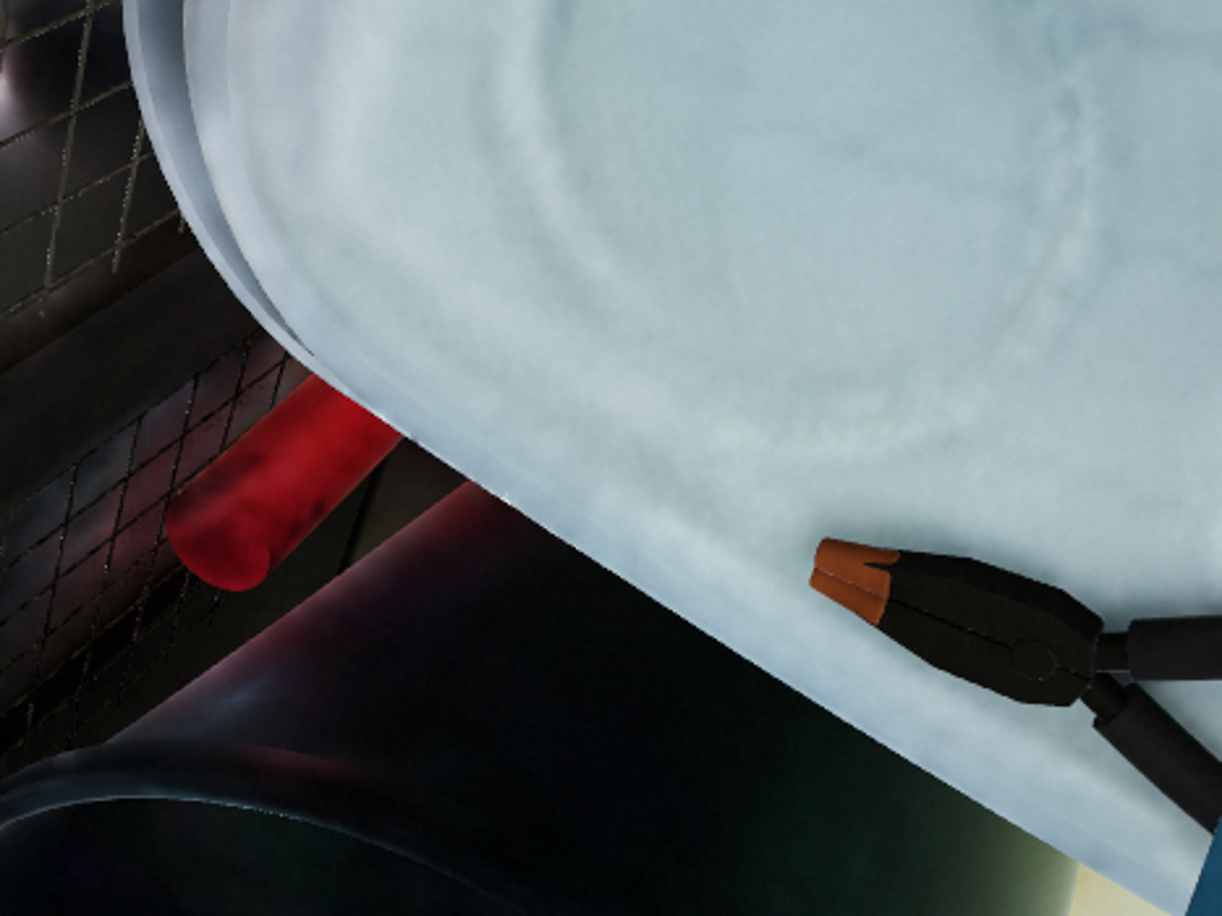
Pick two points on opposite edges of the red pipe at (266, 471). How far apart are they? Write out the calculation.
Actual size ≈ 7.0 cm
Endpoints: (237, 442), (319, 524)
Size in the image = √((319 − 237)² + (524 − 442)²) = 116 px
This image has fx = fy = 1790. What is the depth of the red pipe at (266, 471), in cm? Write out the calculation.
Distance from the camera = focal length × actual size ÷ size in the image = 1790 × 7.0 ÷ 116 = 108.0 cm
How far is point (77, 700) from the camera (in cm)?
131.1
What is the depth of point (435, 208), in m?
0.231
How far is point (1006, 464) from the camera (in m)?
0.218
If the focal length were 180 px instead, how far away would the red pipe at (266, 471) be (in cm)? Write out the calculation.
Distance from the camera = focal length × actual size ÷ size in the image = 180 × 7.0 ÷ 116 = 10.9 cm
